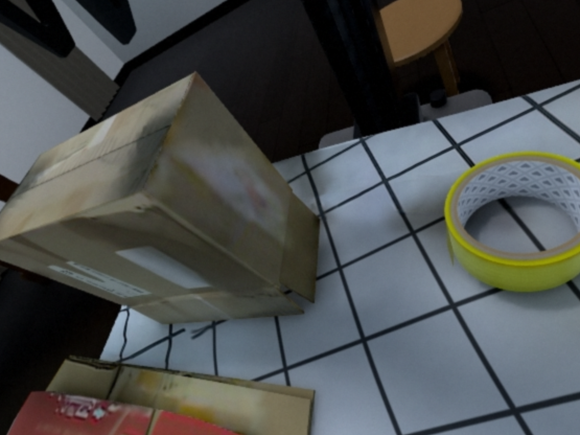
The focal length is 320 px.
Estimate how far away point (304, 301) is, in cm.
31.3
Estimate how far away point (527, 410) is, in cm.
19.9
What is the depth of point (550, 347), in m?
0.209
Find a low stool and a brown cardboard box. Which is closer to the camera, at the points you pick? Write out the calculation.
Low stool: pixel (417, 18), depth ≈ 84.5 cm
Brown cardboard box: pixel (206, 249), depth ≈ 21.9 cm
Depths: 21.9 < 84.5
Closer to the camera: brown cardboard box
